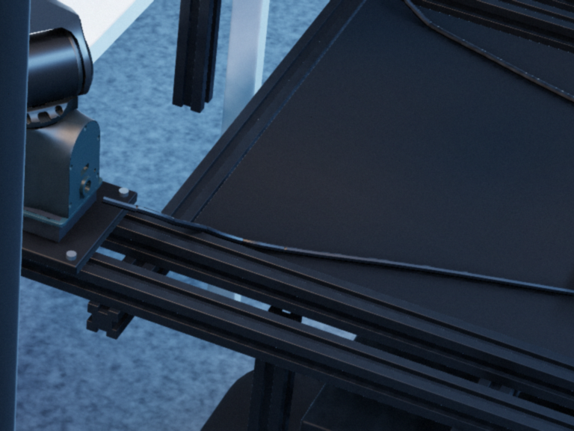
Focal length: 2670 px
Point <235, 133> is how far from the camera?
8.4 ft

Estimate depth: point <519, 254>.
8.0 ft

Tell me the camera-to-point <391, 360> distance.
7.4 ft

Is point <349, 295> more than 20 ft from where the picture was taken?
no

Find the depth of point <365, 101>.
8.6 ft

